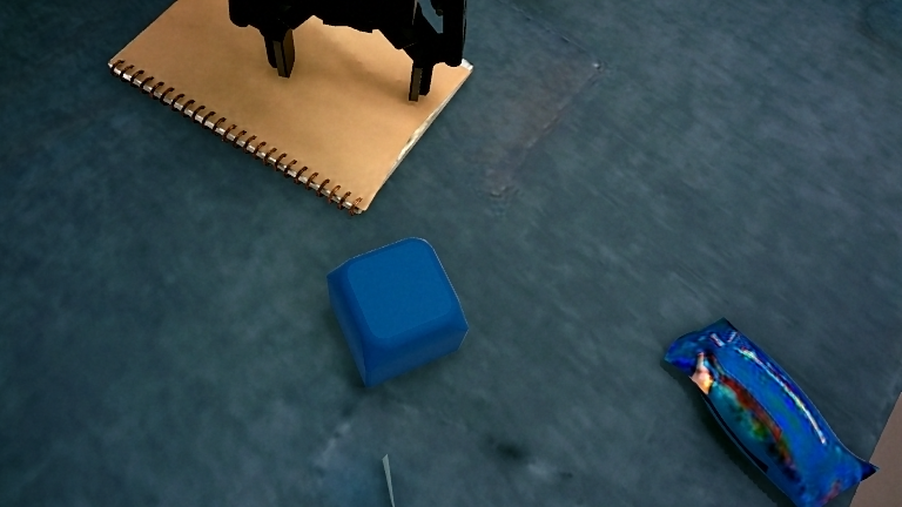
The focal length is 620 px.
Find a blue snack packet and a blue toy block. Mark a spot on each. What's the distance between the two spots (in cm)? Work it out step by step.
Blue snack packet: at (763, 407), depth ≈ 36.1 cm
Blue toy block: at (406, 291), depth ≈ 33.2 cm
Offset across the image ≈ 21.6 cm
Depth offset = 36.1 − 33.2 = 2.9 cm
Total distance = √(offset across the image² + depth offset²) = √(21.6² + 2.9²) = 21.8 cm
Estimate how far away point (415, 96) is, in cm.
43.8
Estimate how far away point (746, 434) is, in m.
0.36
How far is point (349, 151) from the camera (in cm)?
42.4
